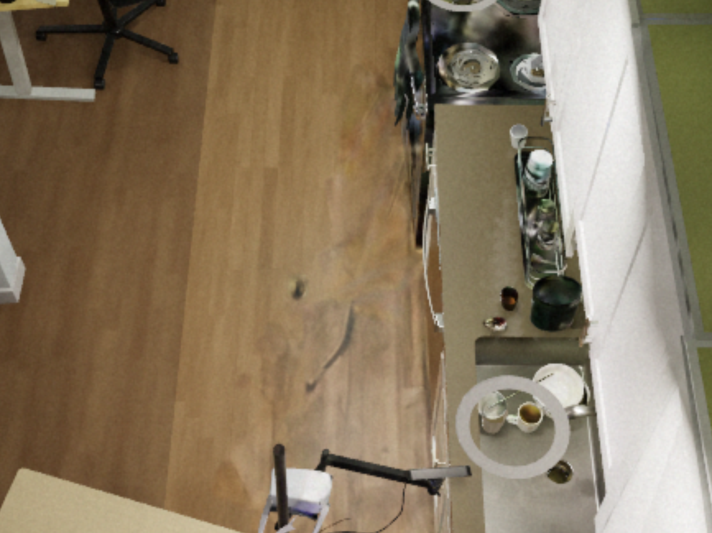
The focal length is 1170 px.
how far apart the dark pot at pixel [561, 301] and the cabinet door at pixel [684, 530]
Measure in meters.
1.69

Looking at this photo, what's the depth of the cabinet door at pixel [684, 530] in meters?
2.18

How far back from the lens is the dark pot at pixel [561, 301] in meters?
3.83

How far is pixel [624, 362] located from pixel [647, 318] in meters?
0.23

Compared with pixel [647, 318], is pixel [209, 430] farther from the camera? Answer yes or no.
yes

Camera-to-pixel [624, 362] range in meters?
2.72

Find the distance between pixel [607, 408] and the camera. Measure in meters.
2.89

Estimate the real-world distance between pixel [214, 364] and pixel [209, 430]. Measure in meters.
0.30

